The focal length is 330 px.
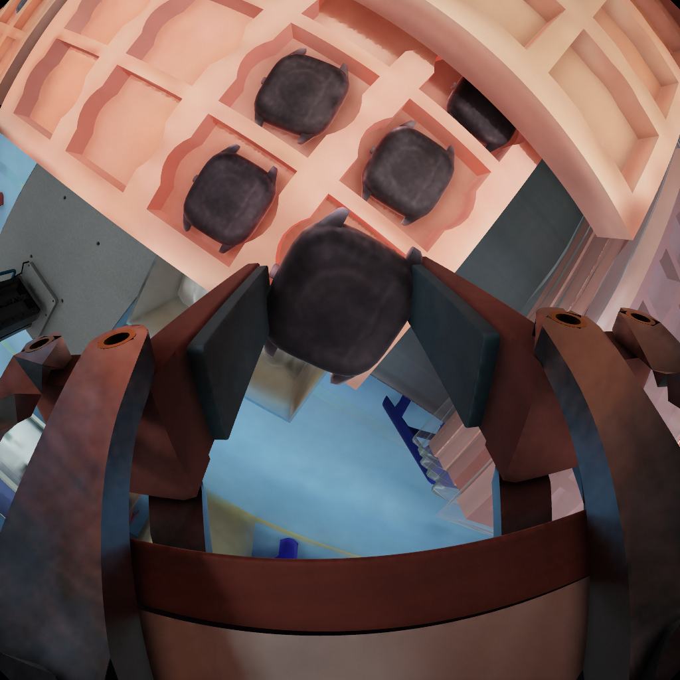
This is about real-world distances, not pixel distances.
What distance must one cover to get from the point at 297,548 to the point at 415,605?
1898 mm

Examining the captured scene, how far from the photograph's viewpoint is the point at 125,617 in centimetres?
1.0

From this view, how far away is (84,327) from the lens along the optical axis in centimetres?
71.3

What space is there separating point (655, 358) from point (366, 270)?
7.5 cm

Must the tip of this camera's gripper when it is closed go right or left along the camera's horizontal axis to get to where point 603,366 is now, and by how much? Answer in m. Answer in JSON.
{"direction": "right", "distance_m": 0.028}

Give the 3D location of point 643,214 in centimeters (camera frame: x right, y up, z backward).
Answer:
(17.2, 7.1, -11.8)

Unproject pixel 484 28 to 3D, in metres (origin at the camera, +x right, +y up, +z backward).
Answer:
(0.063, 0.135, -0.085)

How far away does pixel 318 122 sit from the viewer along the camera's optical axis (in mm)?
139

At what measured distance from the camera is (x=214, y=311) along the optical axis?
61 mm

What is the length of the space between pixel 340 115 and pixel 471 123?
7.2cm

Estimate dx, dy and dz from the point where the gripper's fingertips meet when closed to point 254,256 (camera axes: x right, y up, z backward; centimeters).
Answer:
(-4.3, 2.5, -5.1)

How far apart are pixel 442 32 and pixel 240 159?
117 millimetres

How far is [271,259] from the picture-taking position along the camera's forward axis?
0.158m

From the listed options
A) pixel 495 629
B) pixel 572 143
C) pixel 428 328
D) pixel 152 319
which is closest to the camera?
pixel 495 629

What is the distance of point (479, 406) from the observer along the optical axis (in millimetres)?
54

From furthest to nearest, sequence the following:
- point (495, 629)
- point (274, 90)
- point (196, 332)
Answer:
1. point (274, 90)
2. point (196, 332)
3. point (495, 629)

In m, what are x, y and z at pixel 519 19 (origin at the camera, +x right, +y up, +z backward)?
(0.098, 0.174, -0.096)

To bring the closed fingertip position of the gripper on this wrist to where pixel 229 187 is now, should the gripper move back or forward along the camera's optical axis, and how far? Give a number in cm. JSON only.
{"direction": "forward", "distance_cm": 4.0}

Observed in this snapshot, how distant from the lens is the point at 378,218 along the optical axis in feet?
0.505

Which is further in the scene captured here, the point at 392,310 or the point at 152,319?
the point at 152,319

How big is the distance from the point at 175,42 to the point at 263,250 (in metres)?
0.152

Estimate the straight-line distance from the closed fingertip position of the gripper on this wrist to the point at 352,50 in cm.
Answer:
13.2

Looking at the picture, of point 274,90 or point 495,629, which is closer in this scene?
point 495,629

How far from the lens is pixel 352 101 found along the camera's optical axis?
5.74 inches

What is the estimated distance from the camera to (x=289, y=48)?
0.430 ft

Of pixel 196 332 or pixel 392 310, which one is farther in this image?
pixel 392 310

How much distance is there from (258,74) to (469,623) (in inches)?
8.32
